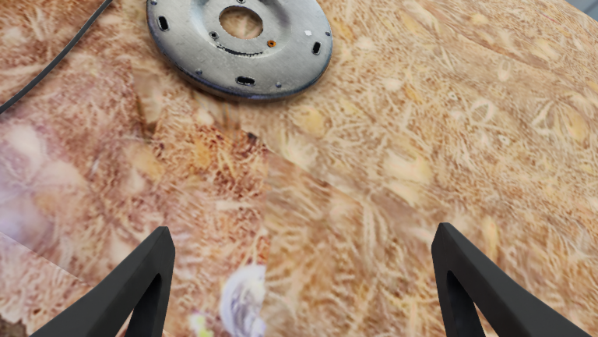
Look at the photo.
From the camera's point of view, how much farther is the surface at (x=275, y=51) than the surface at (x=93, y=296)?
The surface at (x=275, y=51) is farther from the camera than the surface at (x=93, y=296) by 239 millimeters.
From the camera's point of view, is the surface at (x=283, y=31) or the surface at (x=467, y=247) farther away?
Comparing the surface at (x=283, y=31) and the surface at (x=467, y=247), the more distant object is the surface at (x=283, y=31).
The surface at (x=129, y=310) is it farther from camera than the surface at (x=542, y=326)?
yes
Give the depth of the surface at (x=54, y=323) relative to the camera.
Relative to the camera, the surface at (x=54, y=323) sits at a depth of 87 millimeters.
